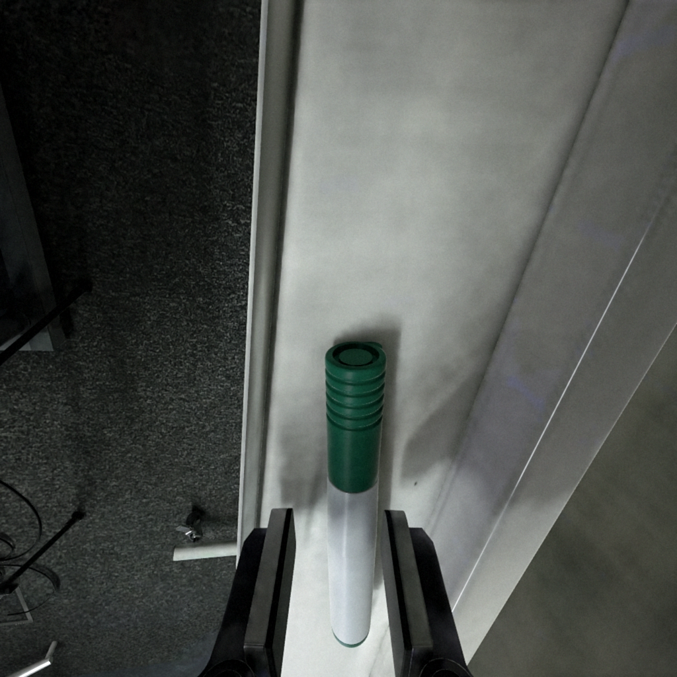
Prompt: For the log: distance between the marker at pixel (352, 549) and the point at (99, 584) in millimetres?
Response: Approx. 1422 mm

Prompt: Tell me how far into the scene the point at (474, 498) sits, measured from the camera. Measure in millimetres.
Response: Approx. 115 mm

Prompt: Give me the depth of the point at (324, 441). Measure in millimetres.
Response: Approx. 111 mm

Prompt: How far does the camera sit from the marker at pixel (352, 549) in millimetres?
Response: Approx. 112 mm

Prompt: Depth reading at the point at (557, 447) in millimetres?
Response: Approx. 93 mm

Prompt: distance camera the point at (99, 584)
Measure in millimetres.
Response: Approx. 1083 mm

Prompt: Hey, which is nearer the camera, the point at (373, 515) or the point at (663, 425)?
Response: The point at (373, 515)

